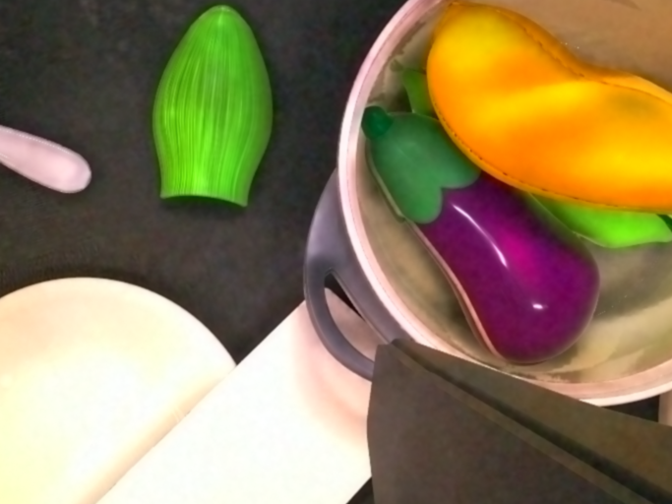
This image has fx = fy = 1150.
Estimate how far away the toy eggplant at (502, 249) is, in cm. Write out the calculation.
Real span ≈ 7.4 cm
Opposite edges: (409, 112), (569, 347)
Span in the image = √((569 − 409)² + (347 − 112)²) = 284 px
Depth = focal length × real span ÷ span in the image = 1150 × 7.4 ÷ 284 = 30.0 cm
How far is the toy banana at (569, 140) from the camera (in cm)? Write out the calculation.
Real span ≈ 3.4 cm
Opposite edges: (544, 196), (603, 66)
Span in the image = √((603 − 544)² + (196 − 66)²) = 143 px
Depth = focal length × real span ÷ span in the image = 1150 × 3.4 ÷ 143 = 27.3 cm
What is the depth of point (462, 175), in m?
0.292
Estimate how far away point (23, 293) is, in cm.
32.4
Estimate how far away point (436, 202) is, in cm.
29.2
